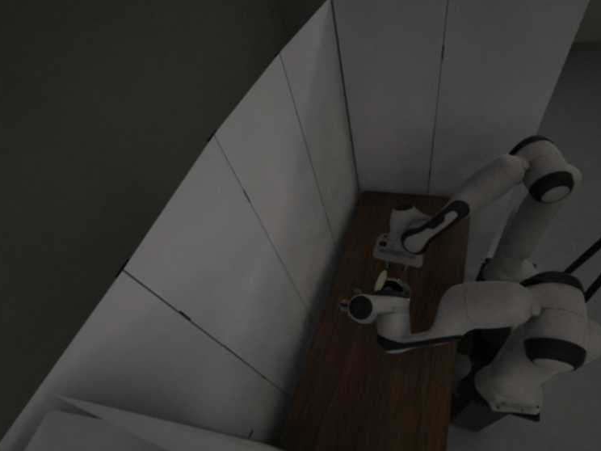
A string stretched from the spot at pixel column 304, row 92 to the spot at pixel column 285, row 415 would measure 1.39 metres.
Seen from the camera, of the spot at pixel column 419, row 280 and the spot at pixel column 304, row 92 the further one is the spot at pixel column 419, row 280.
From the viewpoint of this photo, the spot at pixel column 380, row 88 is 1.41 metres away.
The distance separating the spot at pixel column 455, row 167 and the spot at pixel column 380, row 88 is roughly 0.54 metres.
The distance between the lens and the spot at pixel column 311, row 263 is 1.51 metres.
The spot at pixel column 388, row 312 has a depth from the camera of 0.88 metres.
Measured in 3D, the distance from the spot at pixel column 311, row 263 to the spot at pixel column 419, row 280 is 0.51 metres.
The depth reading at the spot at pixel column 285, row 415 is 1.42 metres.
